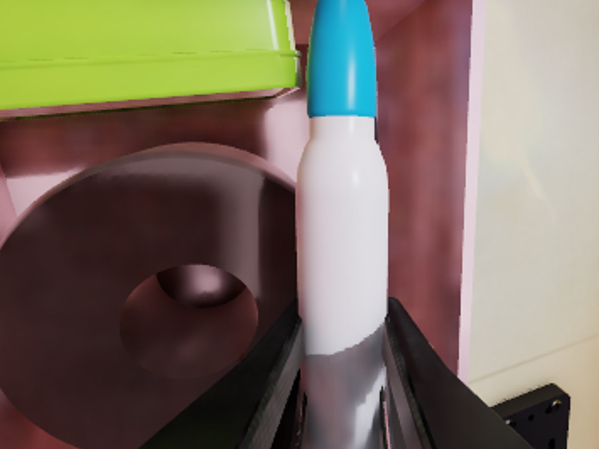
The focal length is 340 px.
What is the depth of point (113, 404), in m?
0.11
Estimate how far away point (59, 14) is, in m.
0.07
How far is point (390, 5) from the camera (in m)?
0.10
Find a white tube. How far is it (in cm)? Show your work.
Pixel: (353, 378)
Endpoints: (302, 330), (382, 330)
Apparent span = 382 − 302 = 80 px
Actual span ≈ 1.9 cm
Depth = focal length × actual span / apparent span = 340 × 1.9 / 80 = 8.1 cm
